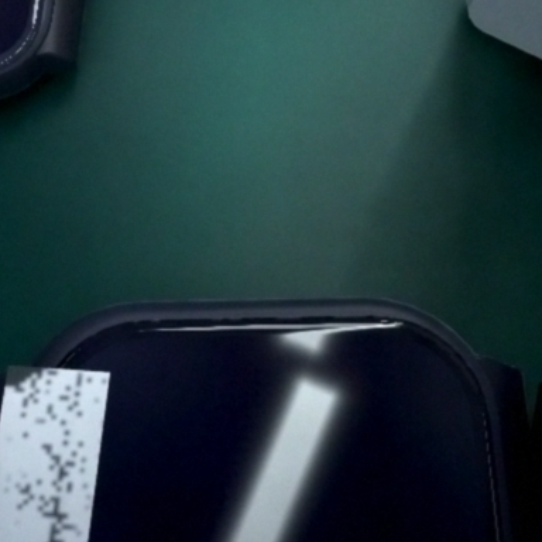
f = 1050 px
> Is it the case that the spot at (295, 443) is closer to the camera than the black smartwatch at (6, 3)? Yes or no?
Yes
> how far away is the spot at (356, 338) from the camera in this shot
About 105 millimetres
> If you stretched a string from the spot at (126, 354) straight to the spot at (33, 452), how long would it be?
About 13 millimetres
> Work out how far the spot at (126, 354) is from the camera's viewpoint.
About 102 millimetres
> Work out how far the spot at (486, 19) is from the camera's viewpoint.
About 185 millimetres
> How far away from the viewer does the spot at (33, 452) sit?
About 98 millimetres
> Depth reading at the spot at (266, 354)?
About 103 millimetres
